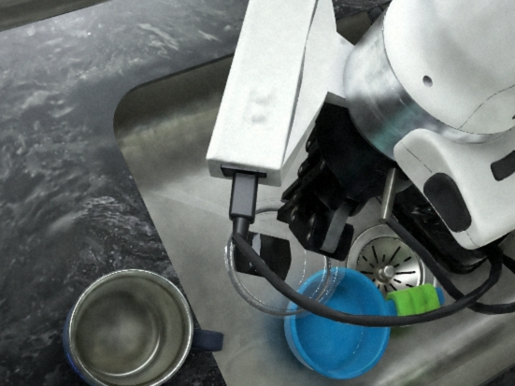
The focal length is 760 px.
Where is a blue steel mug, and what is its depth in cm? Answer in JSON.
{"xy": [131, 315], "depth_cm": 63.8}
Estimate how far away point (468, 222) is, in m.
0.377
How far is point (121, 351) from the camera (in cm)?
62.8
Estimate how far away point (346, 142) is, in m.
0.421
